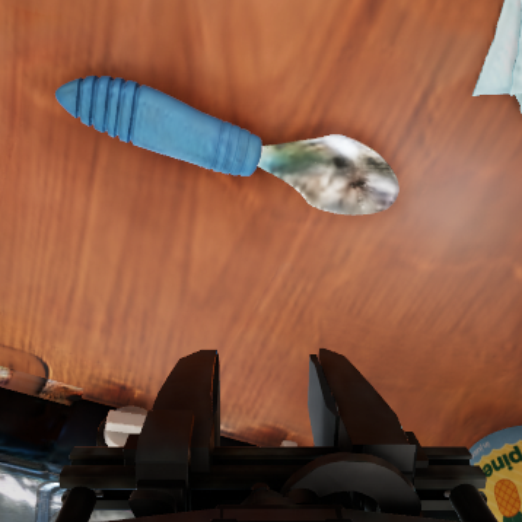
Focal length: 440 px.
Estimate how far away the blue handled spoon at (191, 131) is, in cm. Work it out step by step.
Real size ≈ 13.5 cm
Edge pixels: (55, 93), (399, 191)
Size in the image = √((399 - 55)² + (191 - 93)²) = 358 px
Depth = focal length · real size / size in the image = 440 · 13.5 / 358 = 16.6 cm
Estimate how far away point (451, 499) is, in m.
0.102
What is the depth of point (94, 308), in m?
0.224
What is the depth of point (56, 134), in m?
0.180
